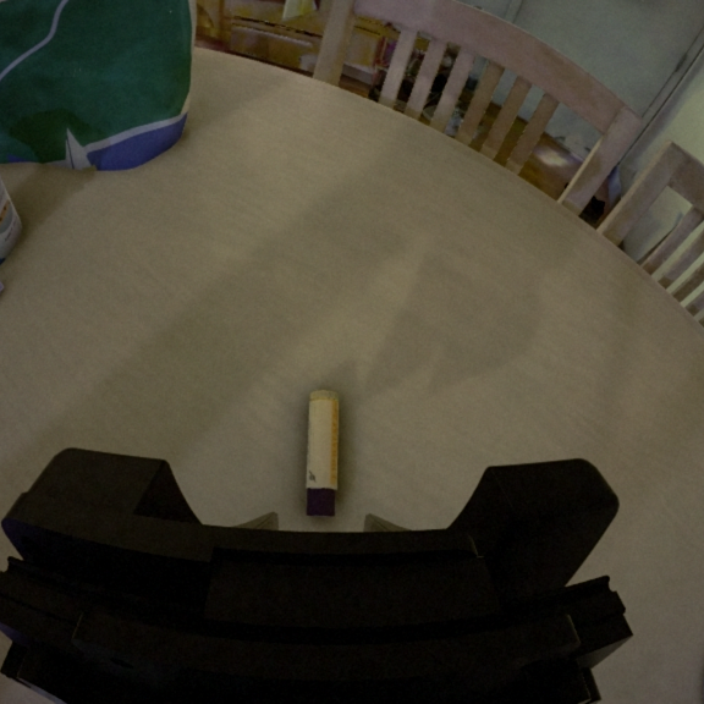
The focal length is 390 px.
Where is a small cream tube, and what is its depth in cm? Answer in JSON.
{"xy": [328, 438], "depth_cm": 19.9}
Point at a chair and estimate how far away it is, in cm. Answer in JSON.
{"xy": [468, 26], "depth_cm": 38.5}
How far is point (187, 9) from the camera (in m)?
0.195
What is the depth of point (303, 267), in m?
0.260
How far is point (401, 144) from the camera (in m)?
0.339
